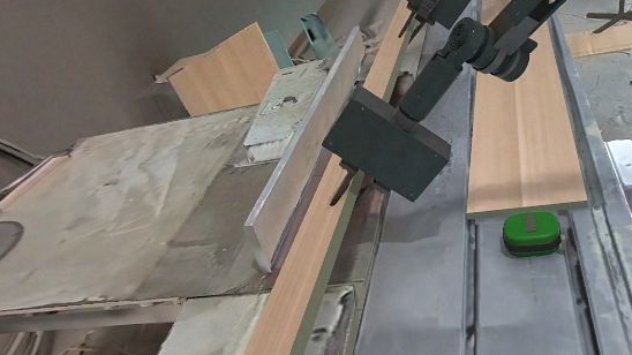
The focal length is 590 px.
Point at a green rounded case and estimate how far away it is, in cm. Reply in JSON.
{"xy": [533, 240], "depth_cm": 76.2}
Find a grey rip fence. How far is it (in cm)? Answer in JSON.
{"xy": [317, 95], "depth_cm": 126.1}
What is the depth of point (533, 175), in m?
0.92
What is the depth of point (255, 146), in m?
1.26
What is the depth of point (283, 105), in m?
1.39
